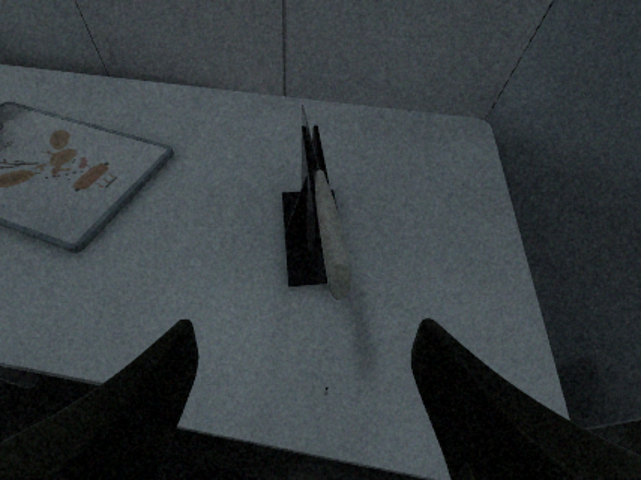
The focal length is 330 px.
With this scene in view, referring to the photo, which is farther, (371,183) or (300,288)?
(371,183)

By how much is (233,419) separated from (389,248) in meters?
0.275

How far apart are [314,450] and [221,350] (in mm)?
137

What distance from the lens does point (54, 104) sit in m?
0.616

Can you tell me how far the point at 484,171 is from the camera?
55.1cm

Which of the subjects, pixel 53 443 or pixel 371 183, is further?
pixel 371 183

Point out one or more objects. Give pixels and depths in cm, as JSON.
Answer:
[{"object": "white cutting board", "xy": [39, 174], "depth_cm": 48.7}]

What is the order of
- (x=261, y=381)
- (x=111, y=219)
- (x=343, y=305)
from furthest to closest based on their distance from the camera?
(x=111, y=219) > (x=343, y=305) > (x=261, y=381)

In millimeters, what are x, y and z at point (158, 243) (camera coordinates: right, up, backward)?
(-218, -5, -435)

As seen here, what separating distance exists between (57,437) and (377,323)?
0.345m

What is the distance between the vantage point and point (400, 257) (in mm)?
441

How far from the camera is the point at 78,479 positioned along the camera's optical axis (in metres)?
0.058

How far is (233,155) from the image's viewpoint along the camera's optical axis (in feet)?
1.801

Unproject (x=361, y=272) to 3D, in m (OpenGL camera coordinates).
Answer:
(0.052, -0.041, -0.424)

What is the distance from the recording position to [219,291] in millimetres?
398

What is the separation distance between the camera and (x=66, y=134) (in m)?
0.547

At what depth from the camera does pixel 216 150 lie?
0.554 meters

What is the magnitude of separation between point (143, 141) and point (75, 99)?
22.8cm
